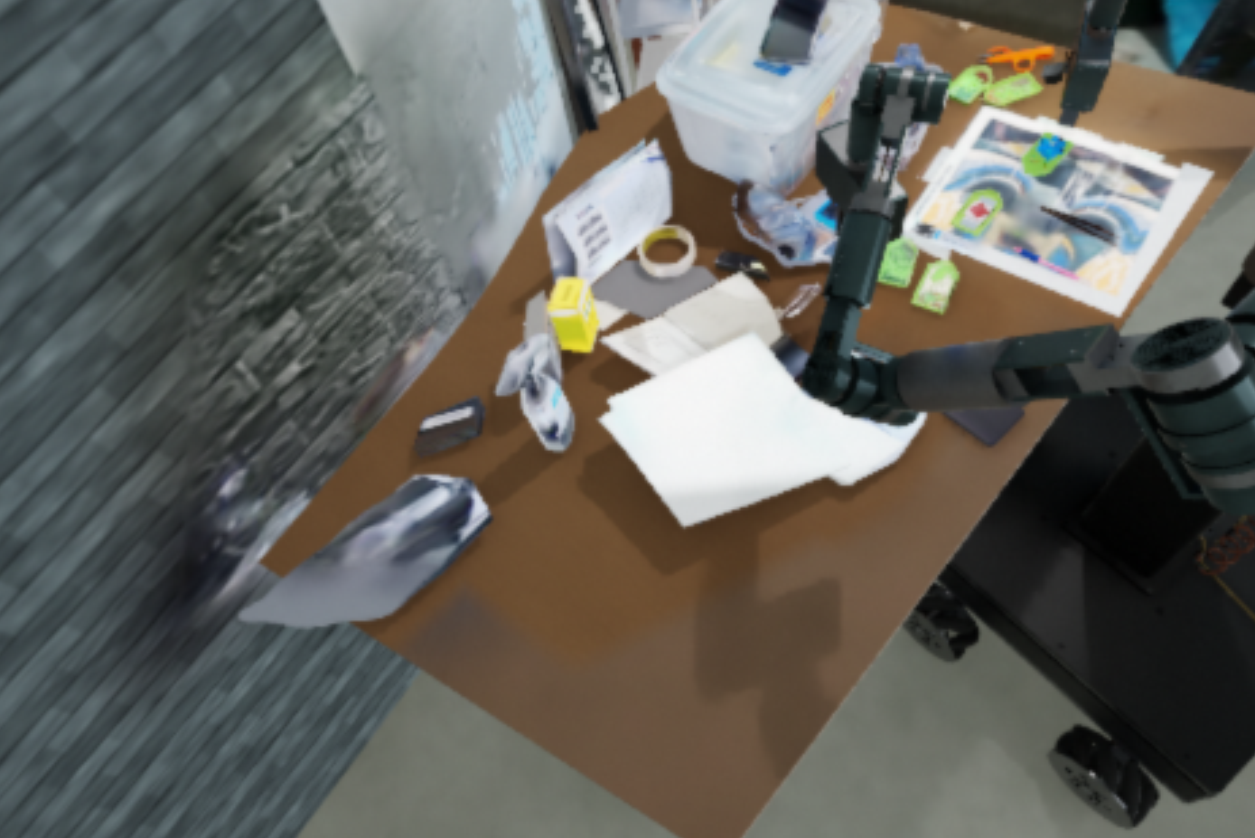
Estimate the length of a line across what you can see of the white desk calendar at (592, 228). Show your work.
Real span ≈ 24.8 cm
Endpoints: (550, 265), (666, 165)
Span in pixels = √((666 − 550)² + (265 − 165)²) = 153 px
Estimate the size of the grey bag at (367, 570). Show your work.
Real span ≈ 30.7 cm
Endpoints: (298, 626), (474, 485)
Span in pixels = √((474 − 298)² + (626 − 485)²) = 226 px
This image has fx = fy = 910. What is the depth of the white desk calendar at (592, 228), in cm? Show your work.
Depth = focal length × real span ÷ span in pixels = 910 × 24.8 ÷ 153 = 147.5 cm
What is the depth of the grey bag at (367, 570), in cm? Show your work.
Depth = focal length × real span ÷ span in pixels = 910 × 30.7 ÷ 226 = 123.6 cm
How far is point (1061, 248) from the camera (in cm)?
138.4
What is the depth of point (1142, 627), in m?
1.523
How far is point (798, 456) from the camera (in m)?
1.248
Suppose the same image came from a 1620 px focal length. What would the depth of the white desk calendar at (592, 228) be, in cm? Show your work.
Depth = focal length × real span ÷ span in pixels = 1620 × 24.8 ÷ 153 = 262.6 cm
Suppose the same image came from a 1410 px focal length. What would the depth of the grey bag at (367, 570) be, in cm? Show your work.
Depth = focal length × real span ÷ span in pixels = 1410 × 30.7 ÷ 226 = 191.5 cm
